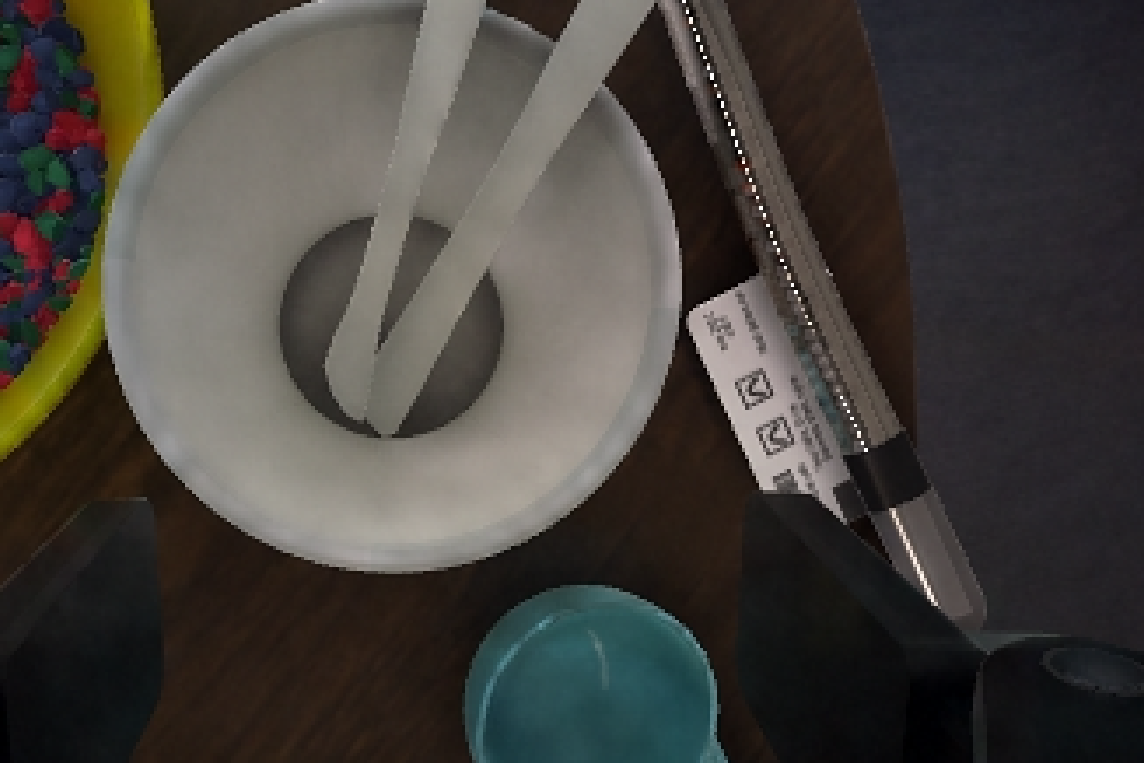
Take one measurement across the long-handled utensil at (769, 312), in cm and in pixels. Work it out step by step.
Physical size ≈ 3.6 cm
Opposite edges: (696, 344), (836, 284)
Apparent size = √((836 − 696)² + (344 − 284)²) = 152 px
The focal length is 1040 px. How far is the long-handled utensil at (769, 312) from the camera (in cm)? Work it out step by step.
Distance from the camera = focal length × physical size ÷ apparent size = 1040 × 3.6 ÷ 152 = 24.6 cm
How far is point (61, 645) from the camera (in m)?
0.078
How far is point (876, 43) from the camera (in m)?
0.922
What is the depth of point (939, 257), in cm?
92.5
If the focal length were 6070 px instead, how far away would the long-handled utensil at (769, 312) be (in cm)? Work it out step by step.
Distance from the camera = focal length × physical size ÷ apparent size = 6070 × 3.6 ÷ 152 = 143.8 cm
